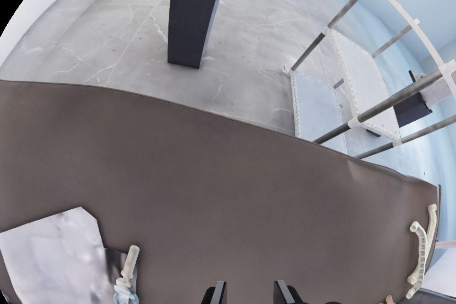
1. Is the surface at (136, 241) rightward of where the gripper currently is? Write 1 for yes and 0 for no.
0
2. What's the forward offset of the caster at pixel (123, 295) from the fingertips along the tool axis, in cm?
around 7.7 cm
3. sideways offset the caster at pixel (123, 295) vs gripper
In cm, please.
17.5 cm left
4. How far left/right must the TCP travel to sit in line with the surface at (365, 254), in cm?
29.9 cm right
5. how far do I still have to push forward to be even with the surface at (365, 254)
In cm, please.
around 25.6 cm
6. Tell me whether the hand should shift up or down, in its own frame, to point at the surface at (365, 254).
down
